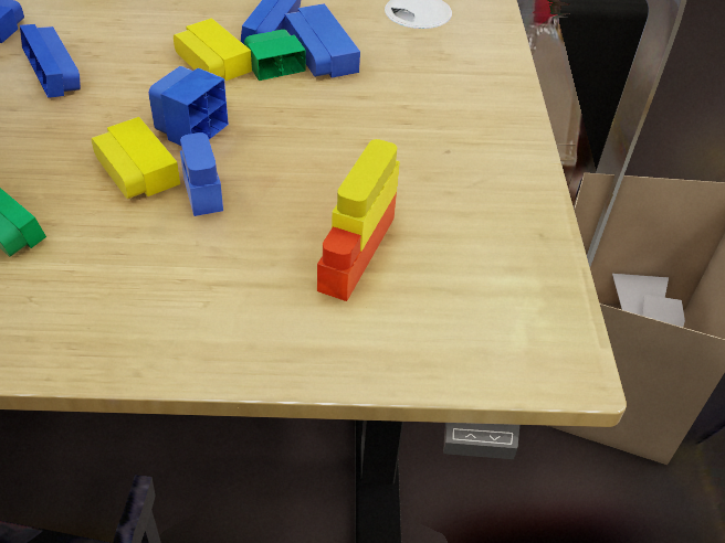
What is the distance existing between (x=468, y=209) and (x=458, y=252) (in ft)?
0.218

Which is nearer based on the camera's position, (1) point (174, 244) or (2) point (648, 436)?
(1) point (174, 244)

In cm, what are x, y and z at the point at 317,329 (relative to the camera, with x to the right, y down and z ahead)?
(-4.1, 5.2, 73.1)

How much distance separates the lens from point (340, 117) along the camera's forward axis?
955 millimetres

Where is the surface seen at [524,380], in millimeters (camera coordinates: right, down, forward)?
(140, 94, 703)

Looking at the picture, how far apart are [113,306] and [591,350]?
43.6 centimetres

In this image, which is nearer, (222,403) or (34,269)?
(222,403)

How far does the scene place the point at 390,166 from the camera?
75.8 centimetres

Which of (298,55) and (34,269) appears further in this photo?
(298,55)

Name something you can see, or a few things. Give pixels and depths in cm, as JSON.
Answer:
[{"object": "yellow block", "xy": [214, 53], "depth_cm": 98.4}, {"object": "large blue block", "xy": [193, 91], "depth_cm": 87.0}, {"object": "red block", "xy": [331, 267], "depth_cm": 73.2}]

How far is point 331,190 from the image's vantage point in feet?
2.834

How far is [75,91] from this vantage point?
0.969 m

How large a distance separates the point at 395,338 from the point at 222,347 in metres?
0.154

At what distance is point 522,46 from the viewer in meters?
1.081

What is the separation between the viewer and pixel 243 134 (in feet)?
3.034

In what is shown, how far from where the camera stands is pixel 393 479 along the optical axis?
4.736 ft

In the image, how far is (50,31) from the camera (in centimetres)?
100.8

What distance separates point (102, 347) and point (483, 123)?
51.1cm
